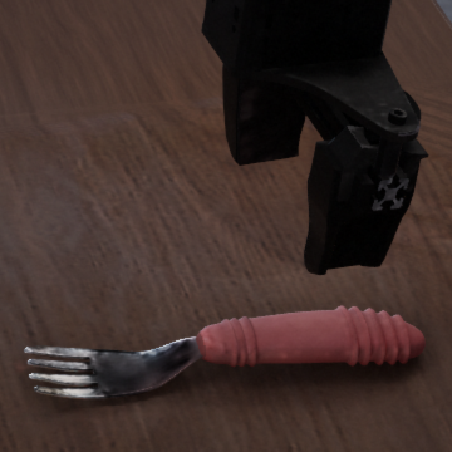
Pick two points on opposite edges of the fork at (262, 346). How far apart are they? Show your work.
True size ≈ 13.3 cm
Endpoints: (28, 375), (417, 328)
Size in pixels = √((417 - 28)² + (375 - 328)²) = 392 px
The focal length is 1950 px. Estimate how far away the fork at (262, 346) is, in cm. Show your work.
Distance = focal length × true size / size in pixels = 1950 × 13.3 / 392 = 66.2 cm
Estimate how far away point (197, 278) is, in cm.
69.5
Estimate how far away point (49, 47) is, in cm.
80.9
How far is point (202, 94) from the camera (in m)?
0.791
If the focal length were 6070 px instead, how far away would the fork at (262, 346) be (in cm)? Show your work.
Distance = focal length × true size / size in pixels = 6070 × 13.3 / 392 = 205.9 cm
